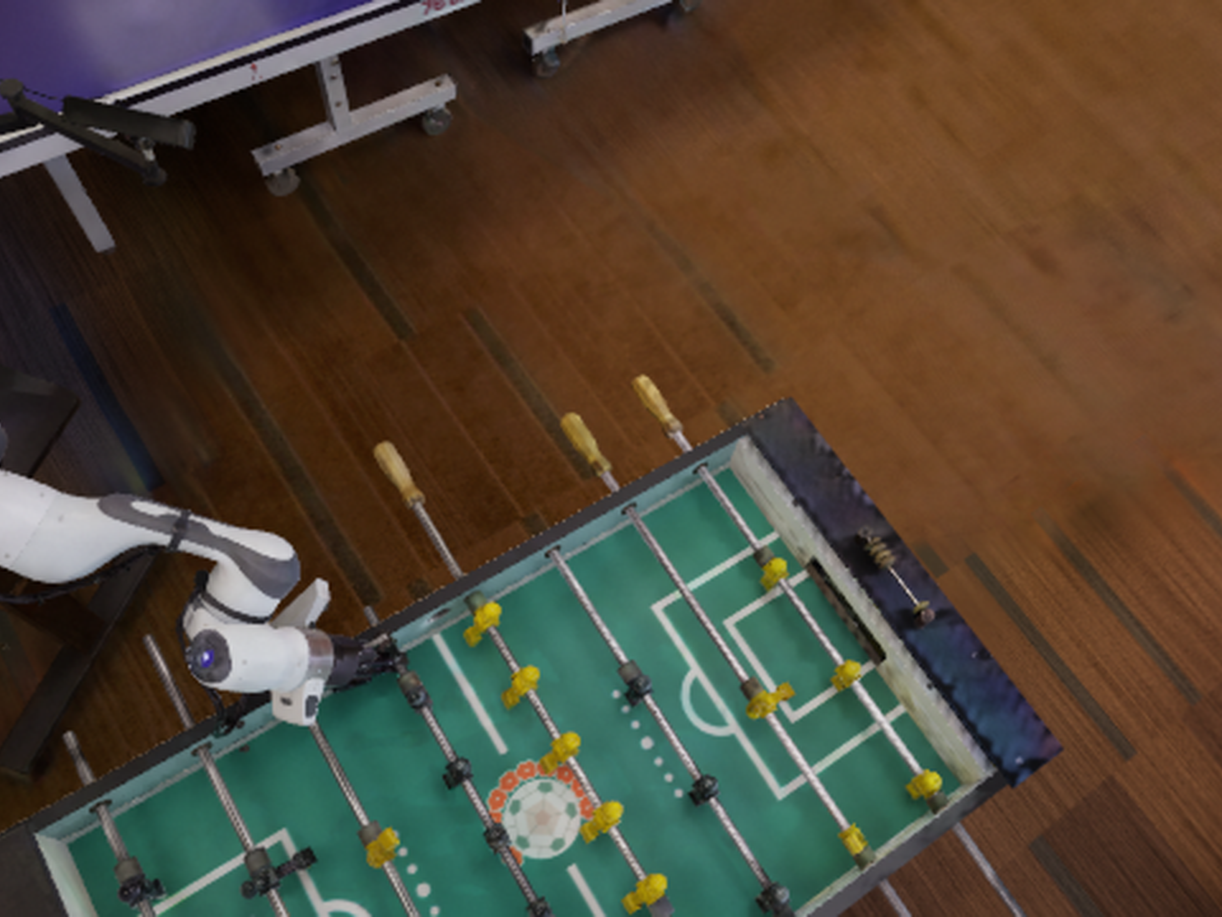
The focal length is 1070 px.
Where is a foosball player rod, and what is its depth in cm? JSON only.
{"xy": [777, 574], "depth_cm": 177.8}
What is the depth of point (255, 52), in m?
2.23
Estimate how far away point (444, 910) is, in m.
1.59
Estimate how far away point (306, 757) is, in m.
1.66
